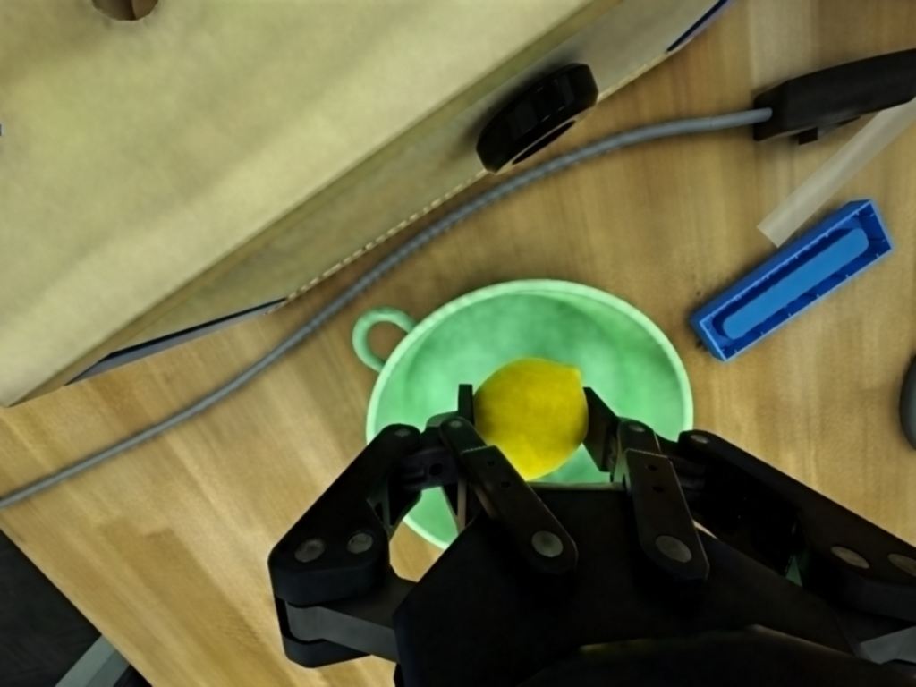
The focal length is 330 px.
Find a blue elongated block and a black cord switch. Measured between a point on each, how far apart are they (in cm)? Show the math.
Blue elongated block: at (733, 331), depth ≈ 18.2 cm
Black cord switch: at (841, 88), depth ≈ 14.5 cm
Gap across the image ≈ 10.8 cm
Depth gap = 18.2 - 14.5 = 3.7 cm
Straight-line distance = √(gap across the image² + depth gap²) = √(10.8² + 3.7²) = 11.4 cm
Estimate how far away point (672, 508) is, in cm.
7.5
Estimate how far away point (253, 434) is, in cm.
21.7
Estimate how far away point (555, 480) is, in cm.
21.6
